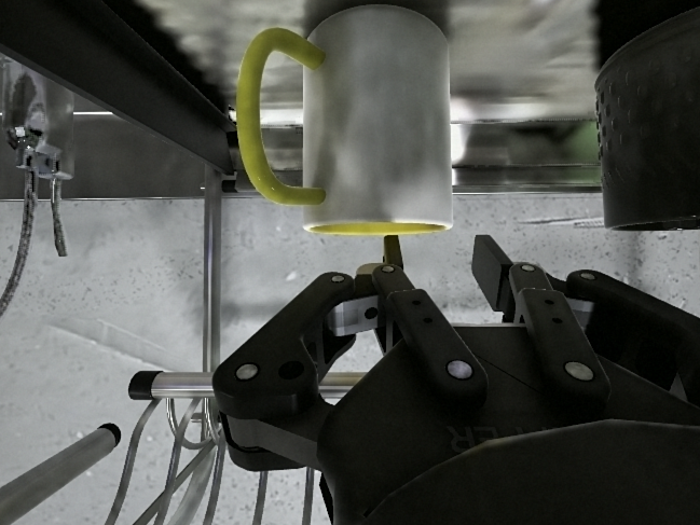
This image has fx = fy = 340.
Find the distance between the dark cup at x=672, y=153 and the spot at pixel x=263, y=447. 213 mm
how far away is the spot at pixel x=261, y=96 from the camera in this shot 241 mm
what depth is the dark cup at x=672, y=153 at 150 mm
Quick one: how much further out is the spot at pixel x=412, y=271 than the spot at pixel x=33, y=477? 218 mm
Give me the depth of the spot at pixel x=263, y=447. 84 mm
